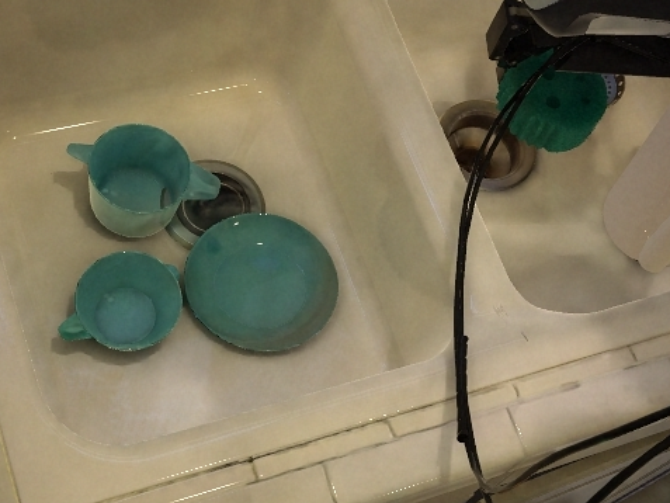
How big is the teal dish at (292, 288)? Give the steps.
Real size: about 15.1 cm
Edge pixels: (184, 281), (338, 281)
Size in the image = 338 - 184 = 154 px
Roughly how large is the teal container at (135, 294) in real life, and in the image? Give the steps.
Real size: about 9.7 cm
Edge pixels: (76, 290), (180, 310)
Size in the image = sqrt((180 - 76)^2 + (310 - 290)^2) = 106 px
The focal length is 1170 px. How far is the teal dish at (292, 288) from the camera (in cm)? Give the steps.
Depth = focal length * real size / size in the image = 1170 * 15.1 / 154 = 114.7 cm
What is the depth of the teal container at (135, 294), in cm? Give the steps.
Depth = focal length * real size / size in the image = 1170 * 9.7 / 106 = 107.1 cm
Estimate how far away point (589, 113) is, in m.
1.100
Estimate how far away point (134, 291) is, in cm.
111.2
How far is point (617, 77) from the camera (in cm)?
130.0
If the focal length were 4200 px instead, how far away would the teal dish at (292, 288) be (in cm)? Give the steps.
Depth = focal length * real size / size in the image = 4200 * 15.1 / 154 = 411.8 cm
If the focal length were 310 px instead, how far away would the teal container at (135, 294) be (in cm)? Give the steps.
Depth = focal length * real size / size in the image = 310 * 9.7 / 106 = 28.4 cm
